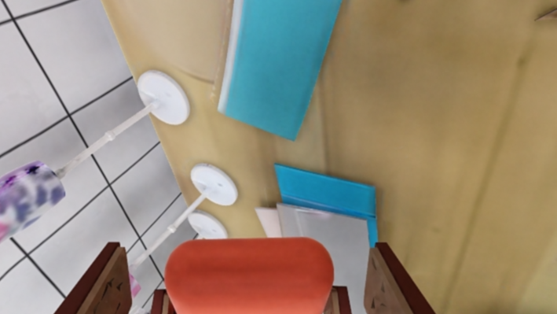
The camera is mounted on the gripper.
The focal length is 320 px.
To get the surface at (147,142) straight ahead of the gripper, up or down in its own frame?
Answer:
In the tool frame, pointing straight at the surface at (147,142) requires the gripper to move down.
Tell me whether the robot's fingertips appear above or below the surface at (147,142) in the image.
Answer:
In the image, the robot's fingertips are below the surface at (147,142).
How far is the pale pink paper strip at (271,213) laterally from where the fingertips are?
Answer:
Taken left-right from the claw, the pale pink paper strip at (271,213) is located 20 mm right.
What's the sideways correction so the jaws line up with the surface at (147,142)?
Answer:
In the left-right direction, the surface at (147,142) is displaced from the claw by 139 mm left.
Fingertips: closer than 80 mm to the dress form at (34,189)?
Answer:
No.
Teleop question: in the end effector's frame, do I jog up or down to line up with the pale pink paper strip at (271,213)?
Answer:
In the tool frame, the vertical direction toward the pale pink paper strip at (271,213) is down.
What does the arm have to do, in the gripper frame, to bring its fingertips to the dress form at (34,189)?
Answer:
The fingertips will meet the dress form at (34,189) after a gripper-frame move of 145 mm left, 30 mm down and 109 mm forward.
